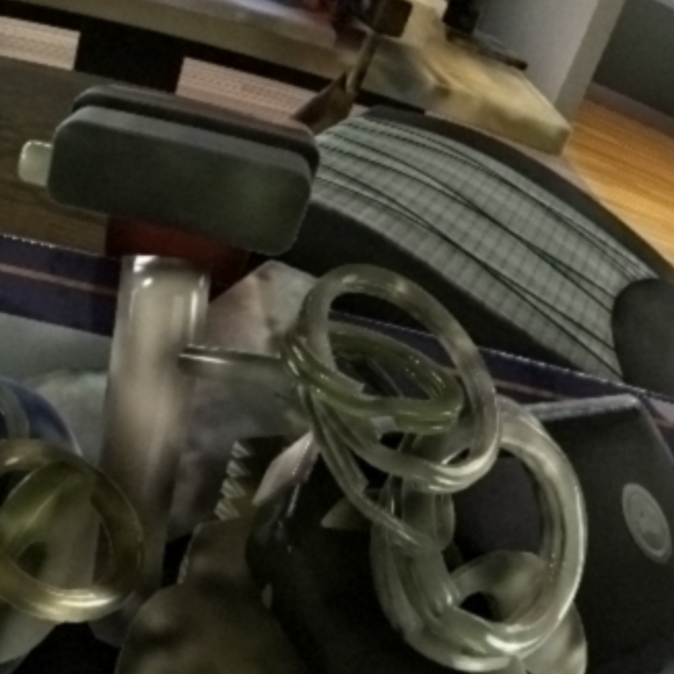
Question: Report the depth value at the surface at <553, 332>. (in centimeters) Answer in a sentence.
Answer: The distance from the camera to the surface at <553, 332> is 15.3 centimetres.

Question: Which sits closer to the camera, the surface at <555, 353> or the surface at <497, 93>, in this frame? Answer in a sentence.
Answer: Looking at the surface at <555, 353> and the surface at <497, 93>, what sits nearer the lens is the surface at <555, 353>.

Question: How much more distant than the surface at <198, 532> is the surface at <339, 95> in centimeters? Answer in a sentence.
Answer: The depth of the surface at <339, 95> exceeds that of the surface at <198, 532> by 45.4 centimetres.

Question: depth check: the surface at <384, 316> vs the surface at <565, 207>, which is farther
Answer in a sentence.
Answer: Of the surface at <384, 316> and the surface at <565, 207>, the one sitting further away is the surface at <565, 207>.

Question: Report the point-to-point distance between the surface at <565, 207> and the surface at <553, 332>. (in centimeters) Answer in a sentence.
Answer: The distance from the surface at <565, 207> to the surface at <553, 332> is 5.1 centimetres.

